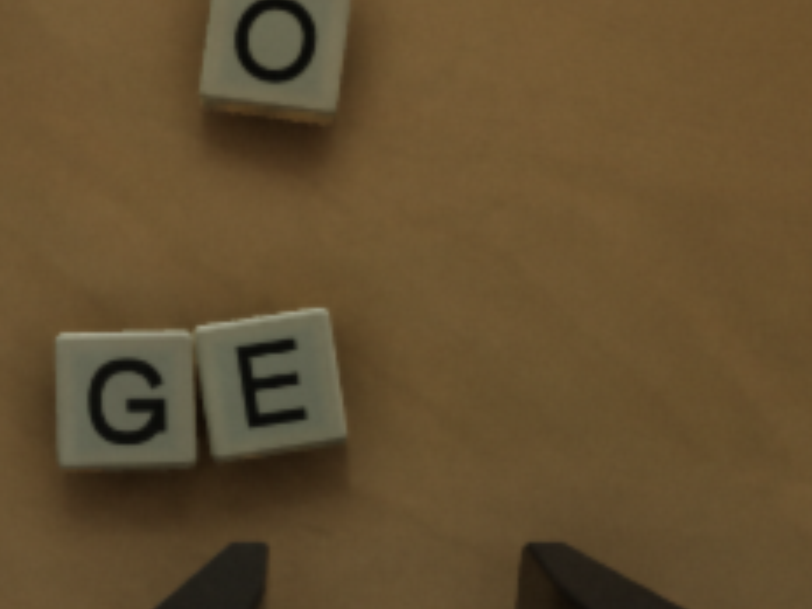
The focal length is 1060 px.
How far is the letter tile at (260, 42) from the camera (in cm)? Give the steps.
True size: about 1.8 cm
Opposite edges: (206, 35), (342, 53)
Size in the image = sqrt((342 - 206)^2 + (53 - 35)^2) = 137 px
Distance = focal length * true size / size in the image = 1060 * 1.8 / 137 = 13.9 cm
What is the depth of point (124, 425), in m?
0.142
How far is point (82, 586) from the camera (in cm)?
14.6
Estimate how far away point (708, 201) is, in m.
0.145
